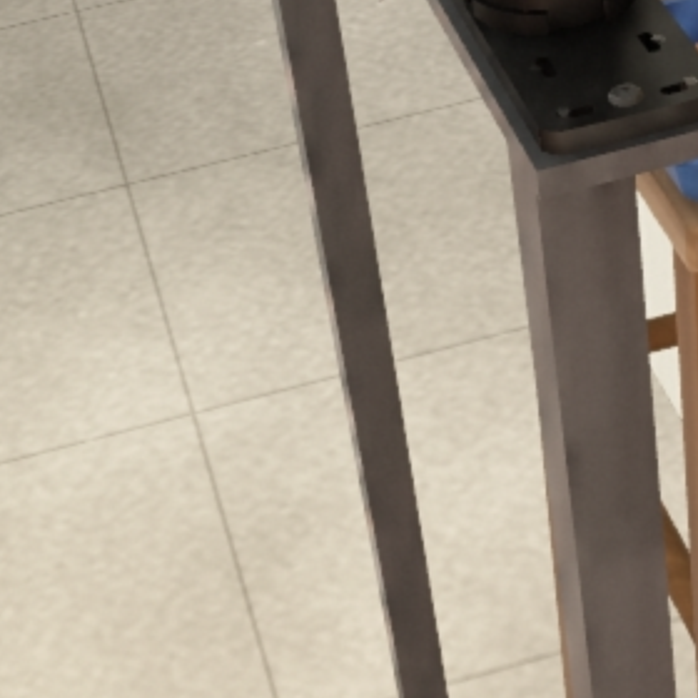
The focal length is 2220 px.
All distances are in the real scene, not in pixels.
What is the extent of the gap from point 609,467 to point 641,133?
236 millimetres

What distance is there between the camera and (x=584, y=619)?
1.035m

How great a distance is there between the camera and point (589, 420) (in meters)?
0.965

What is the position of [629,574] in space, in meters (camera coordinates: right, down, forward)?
(0.130, 0.105, 1.025)

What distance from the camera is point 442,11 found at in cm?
88.3

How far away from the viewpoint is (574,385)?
37.45 inches

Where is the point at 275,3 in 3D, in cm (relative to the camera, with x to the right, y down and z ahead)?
(-5.5, -25.7, 165.2)

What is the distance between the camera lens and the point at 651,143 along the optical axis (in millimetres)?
784

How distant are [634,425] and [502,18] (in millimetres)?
219

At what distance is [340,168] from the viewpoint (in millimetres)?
1721

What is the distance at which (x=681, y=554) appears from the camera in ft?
4.765

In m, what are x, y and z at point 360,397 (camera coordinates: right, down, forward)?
(0.010, 0.041, 1.855)

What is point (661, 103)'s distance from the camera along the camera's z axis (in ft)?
2.575

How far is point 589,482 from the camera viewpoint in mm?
986
